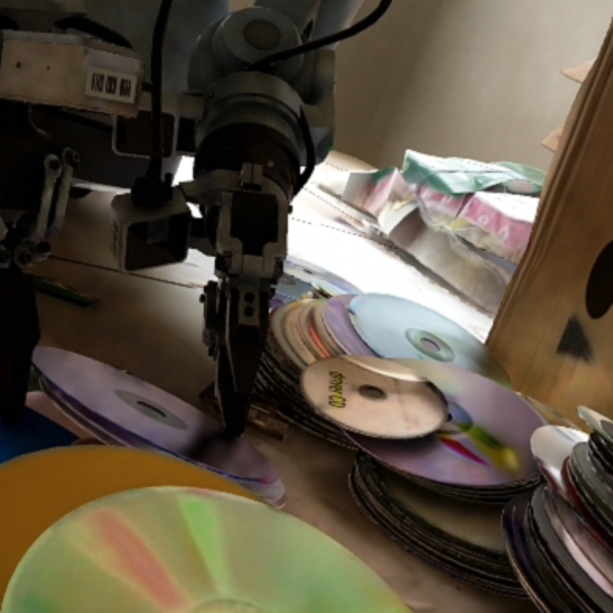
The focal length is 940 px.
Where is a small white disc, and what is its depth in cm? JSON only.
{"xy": [330, 386], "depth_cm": 49.7}
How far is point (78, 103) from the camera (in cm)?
35.4
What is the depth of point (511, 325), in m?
0.672
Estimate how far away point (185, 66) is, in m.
0.743
